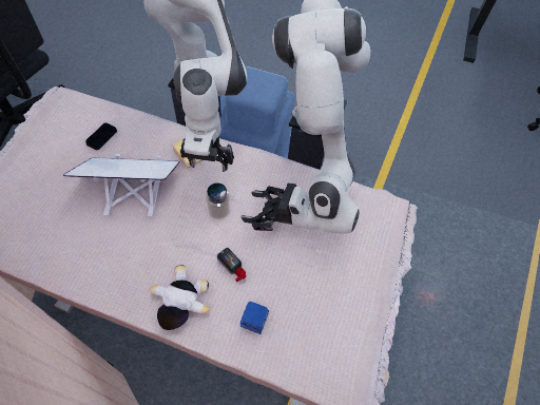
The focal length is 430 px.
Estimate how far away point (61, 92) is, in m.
1.647
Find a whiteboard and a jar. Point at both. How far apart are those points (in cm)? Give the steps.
Whiteboard: at (162, 167), depth ≈ 137.3 cm
Jar: at (223, 211), depth ≈ 135.0 cm
Difference across the image ≈ 23.8 cm
Depth difference = 137.3 - 135.0 = 2.3 cm
Distance = sqrt(difference across the image^2 + depth difference^2) = sqrt(23.8^2 + 2.3^2) = 23.9 cm
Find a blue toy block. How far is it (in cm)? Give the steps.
Position in the image: (250, 320)
Opposite edges: (249, 330), (259, 304)
Apparent size = sqrt((259 - 249)^2 + (330 - 304)^2) = 28 px
True size ≈ 7.5 cm
Depth = focal length * true size / apparent size = 430 * 7.5 / 28 = 115.2 cm
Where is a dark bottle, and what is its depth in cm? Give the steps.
Position in the image: (226, 263)
Opposite edges: (220, 252), (237, 268)
Apparent size = sqrt((237 - 220)^2 + (268 - 252)^2) = 23 px
True size ≈ 7.1 cm
Depth = focal length * true size / apparent size = 430 * 7.1 / 23 = 132.7 cm
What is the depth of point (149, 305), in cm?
123.1
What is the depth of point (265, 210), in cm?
128.0
